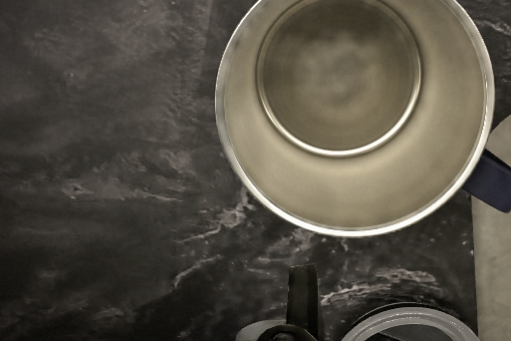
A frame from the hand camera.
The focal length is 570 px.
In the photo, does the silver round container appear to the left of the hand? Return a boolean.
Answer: true
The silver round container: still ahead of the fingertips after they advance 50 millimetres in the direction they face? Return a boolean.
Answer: true
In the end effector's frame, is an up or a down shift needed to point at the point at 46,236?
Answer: down
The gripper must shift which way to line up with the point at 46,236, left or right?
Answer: left
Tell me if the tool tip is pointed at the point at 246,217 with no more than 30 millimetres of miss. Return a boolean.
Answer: false
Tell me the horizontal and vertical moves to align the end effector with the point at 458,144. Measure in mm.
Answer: right by 18 millimetres; up by 34 millimetres
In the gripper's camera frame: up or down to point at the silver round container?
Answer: up
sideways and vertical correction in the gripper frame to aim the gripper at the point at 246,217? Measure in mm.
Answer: left by 68 millimetres; down by 23 millimetres
